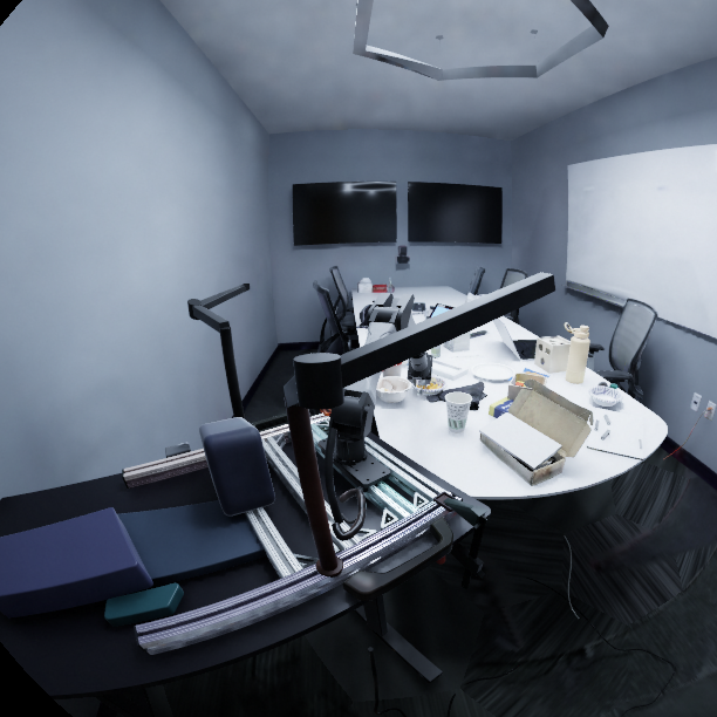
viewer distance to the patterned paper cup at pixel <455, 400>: 111.1 centimetres
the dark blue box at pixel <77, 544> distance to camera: 40.5 centimetres
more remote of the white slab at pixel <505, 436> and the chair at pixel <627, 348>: the chair
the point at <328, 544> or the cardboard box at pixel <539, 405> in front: the point at <328, 544>
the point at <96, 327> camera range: 106.1 centimetres
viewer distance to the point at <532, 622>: 97.4 centimetres
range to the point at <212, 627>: 36.1 centimetres
